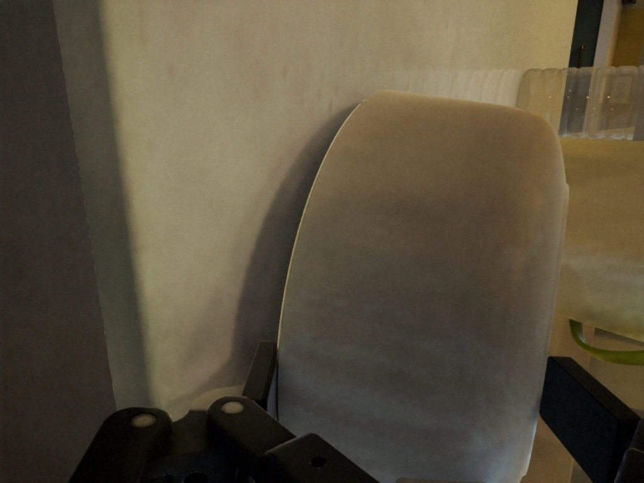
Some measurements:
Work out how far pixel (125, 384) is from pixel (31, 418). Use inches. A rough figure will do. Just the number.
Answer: 3
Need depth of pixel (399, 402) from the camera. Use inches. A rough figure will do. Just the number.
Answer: 5
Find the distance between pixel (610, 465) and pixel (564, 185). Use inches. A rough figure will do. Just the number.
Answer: 3
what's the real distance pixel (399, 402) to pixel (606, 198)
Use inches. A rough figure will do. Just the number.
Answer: 17
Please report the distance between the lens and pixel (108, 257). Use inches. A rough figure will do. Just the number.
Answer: 5
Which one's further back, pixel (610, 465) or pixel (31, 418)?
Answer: pixel (31, 418)
